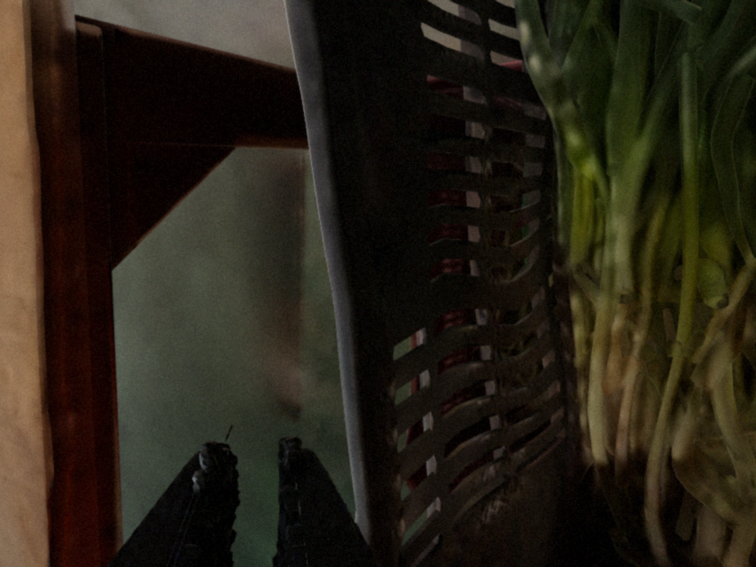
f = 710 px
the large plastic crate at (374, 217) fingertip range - 15 centimetres
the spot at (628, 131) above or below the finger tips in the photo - above
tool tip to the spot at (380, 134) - 17 centimetres
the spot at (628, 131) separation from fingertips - 30 centimetres
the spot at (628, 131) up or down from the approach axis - down
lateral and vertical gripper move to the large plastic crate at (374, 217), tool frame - right by 3 centimetres, down by 3 centimetres
